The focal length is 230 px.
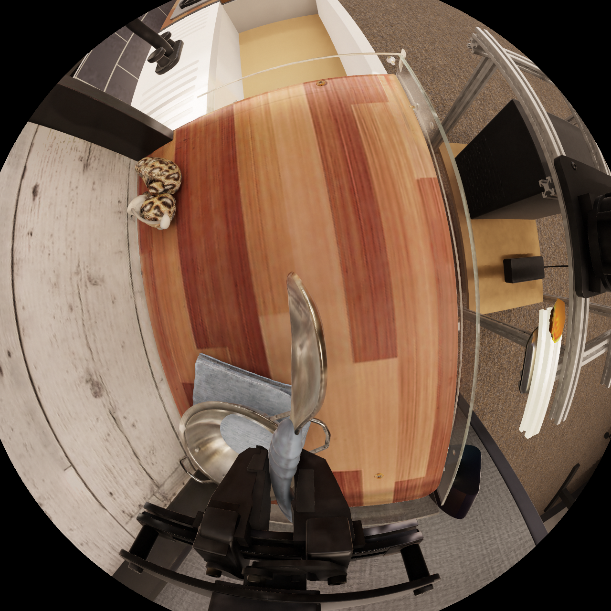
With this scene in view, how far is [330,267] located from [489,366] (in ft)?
2.686

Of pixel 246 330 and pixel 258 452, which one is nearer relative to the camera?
pixel 258 452

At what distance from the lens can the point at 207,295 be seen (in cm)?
15.6

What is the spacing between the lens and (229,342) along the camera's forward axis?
0.159 meters

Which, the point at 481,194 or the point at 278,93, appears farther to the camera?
the point at 481,194

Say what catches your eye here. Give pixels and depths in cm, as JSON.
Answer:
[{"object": "silver metal pot", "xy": [192, 431], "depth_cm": 14.5}, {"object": "spoon", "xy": [290, 445], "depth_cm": 6.6}]

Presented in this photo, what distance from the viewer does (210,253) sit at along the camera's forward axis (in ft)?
0.497

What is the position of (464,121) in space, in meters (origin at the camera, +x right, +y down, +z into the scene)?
(0.569, -0.656, 0.489)

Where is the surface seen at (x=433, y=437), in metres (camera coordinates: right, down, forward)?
(0.104, 0.107, 0.144)

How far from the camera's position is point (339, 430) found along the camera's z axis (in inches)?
6.12

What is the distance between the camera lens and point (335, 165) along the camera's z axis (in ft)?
0.423

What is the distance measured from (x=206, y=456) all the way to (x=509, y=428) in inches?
45.28

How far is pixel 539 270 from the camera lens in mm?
358

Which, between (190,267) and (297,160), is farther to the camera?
(190,267)

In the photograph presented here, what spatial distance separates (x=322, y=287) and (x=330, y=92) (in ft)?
0.492

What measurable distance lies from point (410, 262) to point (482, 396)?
2.780 ft

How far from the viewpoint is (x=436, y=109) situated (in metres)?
0.502

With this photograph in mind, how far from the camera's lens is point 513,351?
580 millimetres
